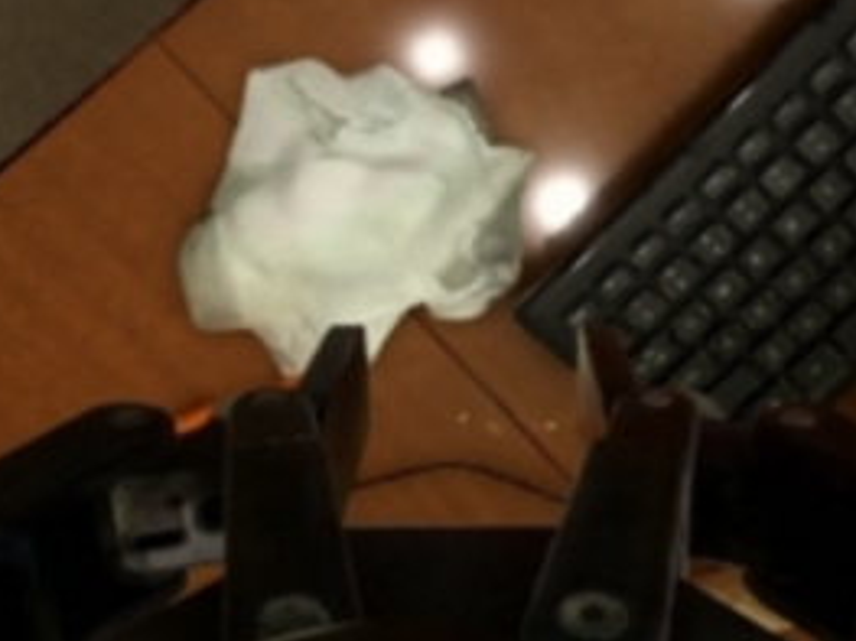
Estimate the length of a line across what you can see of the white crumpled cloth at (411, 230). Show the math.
Physical size ~ 13.1 cm
Endpoints: (208, 208), (523, 243)
Apparent size = sqrt((523 - 208)**2 + (243 - 208)**2) = 317 px
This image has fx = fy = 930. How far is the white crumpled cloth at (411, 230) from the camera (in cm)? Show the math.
Depth = focal length * physical size / apparent size = 930 * 13.1 / 317 = 38.4 cm
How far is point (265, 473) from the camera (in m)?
0.102
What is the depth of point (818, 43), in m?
0.355
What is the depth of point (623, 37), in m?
0.373
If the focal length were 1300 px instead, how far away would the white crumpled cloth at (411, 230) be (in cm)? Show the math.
Depth = focal length * physical size / apparent size = 1300 * 13.1 / 317 = 53.7 cm
